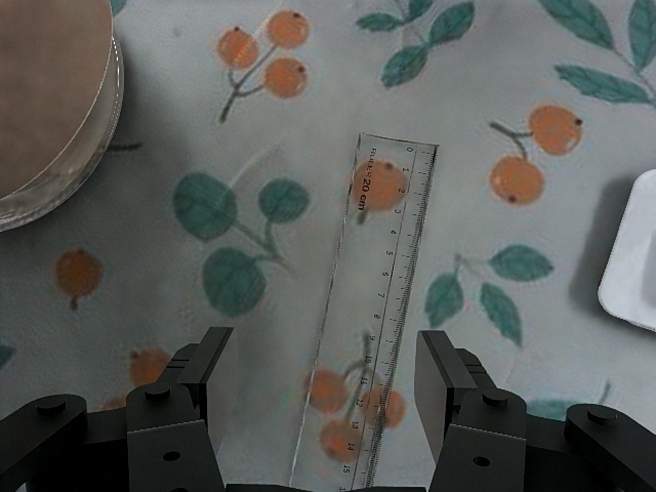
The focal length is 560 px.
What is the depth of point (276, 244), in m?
0.267
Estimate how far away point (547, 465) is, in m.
0.104
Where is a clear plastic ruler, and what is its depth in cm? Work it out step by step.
Location: (343, 381)
Edges: (325, 308), (404, 324)
Apparent size = sqrt((404 - 325)^2 + (324 - 308)^2) = 81 px
Real size ≈ 3.7 cm
Depth = focal length * real size / apparent size = 560 * 3.7 / 81 = 25.6 cm
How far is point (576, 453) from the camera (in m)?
0.102
